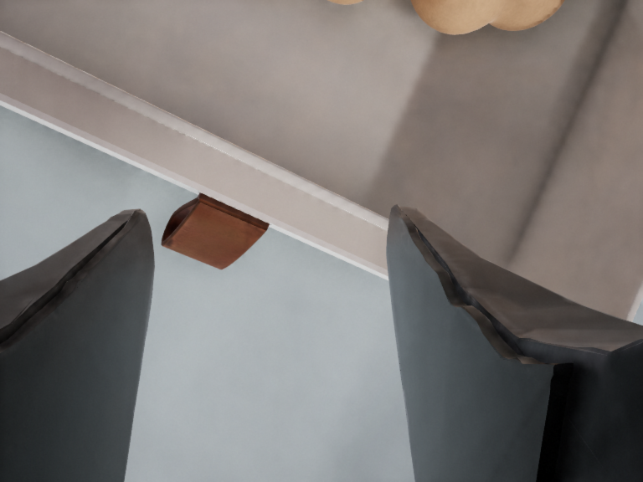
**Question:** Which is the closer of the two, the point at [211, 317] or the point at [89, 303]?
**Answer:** the point at [89, 303]

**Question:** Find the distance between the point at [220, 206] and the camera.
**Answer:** 19 cm

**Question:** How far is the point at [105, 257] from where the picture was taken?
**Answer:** 11 cm

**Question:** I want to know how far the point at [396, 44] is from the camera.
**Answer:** 26 cm

